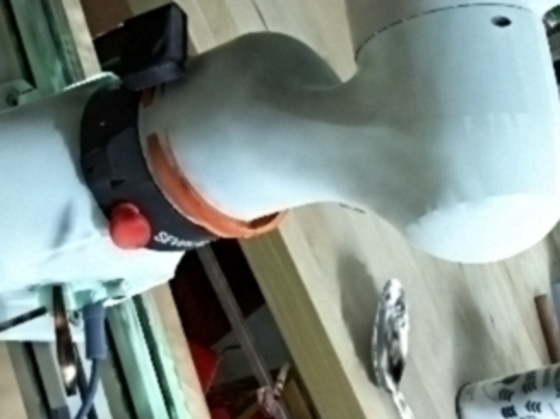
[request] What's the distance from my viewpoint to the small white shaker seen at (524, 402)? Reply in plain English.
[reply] The scene depth at the small white shaker seen at (524, 402) is 1259 millimeters.
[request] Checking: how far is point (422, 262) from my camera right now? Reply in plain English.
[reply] Seen from the camera, point (422, 262) lies at a depth of 1322 millimeters.
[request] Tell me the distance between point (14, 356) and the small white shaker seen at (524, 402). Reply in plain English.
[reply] The distance from point (14, 356) to the small white shaker seen at (524, 402) is 449 millimeters.
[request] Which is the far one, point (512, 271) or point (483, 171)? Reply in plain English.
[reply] Between point (483, 171) and point (512, 271), the one that lies farther from the camera is point (512, 271).
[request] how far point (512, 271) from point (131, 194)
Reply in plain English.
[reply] The 3D distance between point (512, 271) and point (131, 194) comes to 609 millimeters.
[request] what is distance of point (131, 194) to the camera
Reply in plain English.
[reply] Seen from the camera, point (131, 194) lies at a depth of 933 millimeters.
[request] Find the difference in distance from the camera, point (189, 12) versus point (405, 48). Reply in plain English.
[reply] Seen from the camera, point (189, 12) lies further off than point (405, 48) by about 339 millimeters.
